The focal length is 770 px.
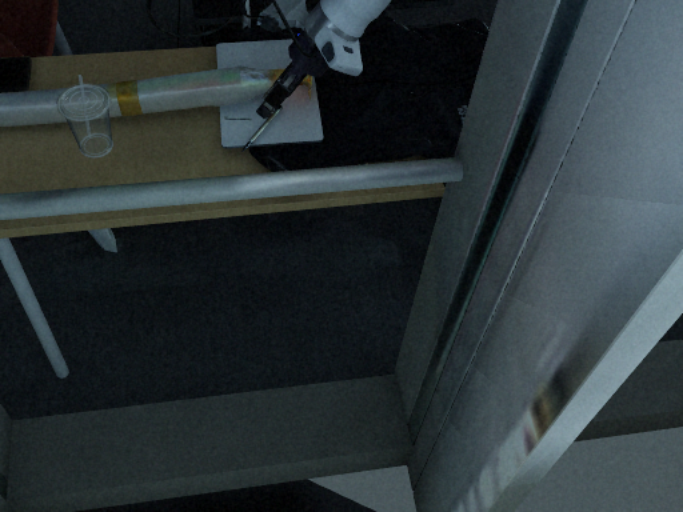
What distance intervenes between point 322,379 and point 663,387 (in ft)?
2.994

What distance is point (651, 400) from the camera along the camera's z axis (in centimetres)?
203.6

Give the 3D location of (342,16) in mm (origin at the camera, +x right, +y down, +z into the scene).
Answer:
(1, -383, 1235)

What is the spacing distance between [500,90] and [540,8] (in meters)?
0.170

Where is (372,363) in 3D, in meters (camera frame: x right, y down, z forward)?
(0.084, 0.286, 2.057)

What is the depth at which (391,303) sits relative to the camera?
2168 millimetres

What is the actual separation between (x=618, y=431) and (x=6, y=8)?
82.30 inches

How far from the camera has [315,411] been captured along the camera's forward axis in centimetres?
195.6

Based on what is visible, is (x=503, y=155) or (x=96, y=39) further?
(x=96, y=39)

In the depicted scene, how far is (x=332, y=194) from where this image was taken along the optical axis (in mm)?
1480

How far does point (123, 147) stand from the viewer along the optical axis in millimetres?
1512

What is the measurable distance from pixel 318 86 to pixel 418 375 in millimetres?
687

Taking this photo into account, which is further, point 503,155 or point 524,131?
point 503,155

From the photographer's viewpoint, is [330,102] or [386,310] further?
[386,310]

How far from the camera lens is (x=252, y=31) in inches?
66.79

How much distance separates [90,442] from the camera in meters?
1.871

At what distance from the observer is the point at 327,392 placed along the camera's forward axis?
198.7cm
